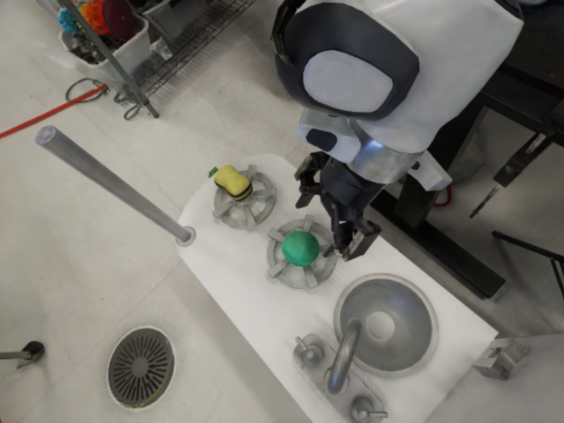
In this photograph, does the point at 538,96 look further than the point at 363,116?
Yes

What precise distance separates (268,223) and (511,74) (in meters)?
0.44

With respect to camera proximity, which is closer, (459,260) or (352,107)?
(352,107)

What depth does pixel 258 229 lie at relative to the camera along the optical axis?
644 mm

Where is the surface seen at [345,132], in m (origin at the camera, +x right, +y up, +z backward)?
(0.062, 0.078, -0.319)

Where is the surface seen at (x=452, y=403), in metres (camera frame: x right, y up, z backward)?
(0.234, -0.263, -0.445)

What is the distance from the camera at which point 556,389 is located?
0.917 feet

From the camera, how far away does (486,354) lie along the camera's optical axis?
481 mm

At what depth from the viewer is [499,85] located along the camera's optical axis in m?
0.38

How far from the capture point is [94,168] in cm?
39.8

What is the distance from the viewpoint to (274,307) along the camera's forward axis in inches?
22.73

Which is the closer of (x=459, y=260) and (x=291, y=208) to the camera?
(x=291, y=208)

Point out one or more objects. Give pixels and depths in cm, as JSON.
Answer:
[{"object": "tap knob", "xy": [315, 357], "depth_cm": 47.7}, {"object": "green toy", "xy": [300, 255], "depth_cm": 53.2}, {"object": "gray sink bowl", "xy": [388, 307], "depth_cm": 59.7}, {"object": "tap spout", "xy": [355, 330], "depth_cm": 39.9}]

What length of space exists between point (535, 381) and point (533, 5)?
17.25 inches

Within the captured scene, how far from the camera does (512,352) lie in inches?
14.95

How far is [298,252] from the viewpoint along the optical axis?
0.53 meters

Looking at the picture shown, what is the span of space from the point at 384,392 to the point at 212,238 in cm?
40.5

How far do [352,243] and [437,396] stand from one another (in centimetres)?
28.8
